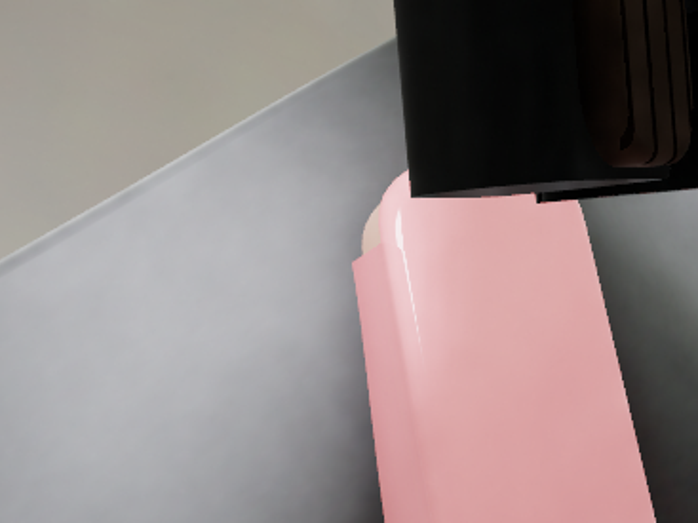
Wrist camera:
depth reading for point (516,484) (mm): 124
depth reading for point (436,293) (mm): 128
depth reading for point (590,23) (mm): 47
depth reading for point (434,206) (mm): 131
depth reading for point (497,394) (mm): 127
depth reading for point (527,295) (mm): 133
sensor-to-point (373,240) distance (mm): 137
